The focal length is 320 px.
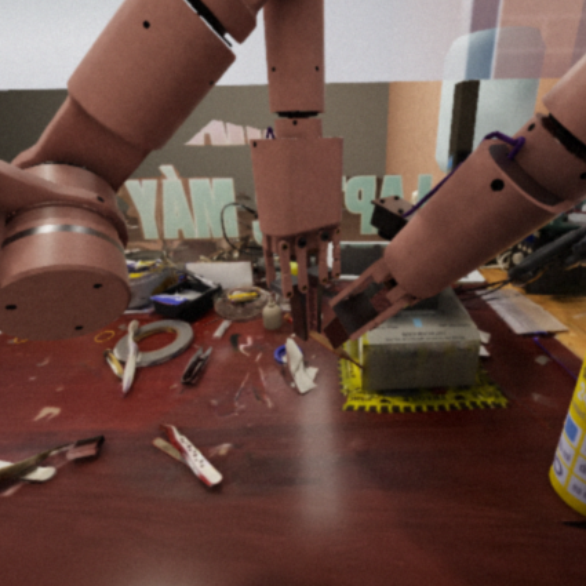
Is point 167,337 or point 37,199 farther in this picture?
point 167,337

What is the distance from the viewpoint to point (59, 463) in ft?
1.53

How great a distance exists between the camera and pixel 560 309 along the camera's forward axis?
25.72 inches

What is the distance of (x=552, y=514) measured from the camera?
0.35m

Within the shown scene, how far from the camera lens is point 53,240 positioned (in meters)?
0.18

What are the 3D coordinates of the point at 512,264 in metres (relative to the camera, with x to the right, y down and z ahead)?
(0.575, -0.088, 0.762)

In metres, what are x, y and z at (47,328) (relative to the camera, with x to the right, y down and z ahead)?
(-0.140, 0.015, 0.204)

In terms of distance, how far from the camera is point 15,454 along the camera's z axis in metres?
0.49

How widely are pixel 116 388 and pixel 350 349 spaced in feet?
1.30

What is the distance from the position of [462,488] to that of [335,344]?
0.835 feet

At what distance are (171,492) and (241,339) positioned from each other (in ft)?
0.93

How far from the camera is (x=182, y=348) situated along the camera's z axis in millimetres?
647

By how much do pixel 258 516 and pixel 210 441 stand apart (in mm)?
119

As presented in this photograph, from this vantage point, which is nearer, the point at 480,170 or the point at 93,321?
the point at 480,170

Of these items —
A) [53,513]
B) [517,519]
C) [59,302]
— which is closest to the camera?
[59,302]

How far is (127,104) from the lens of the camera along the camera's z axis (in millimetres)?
195

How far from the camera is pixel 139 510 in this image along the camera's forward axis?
1.330ft
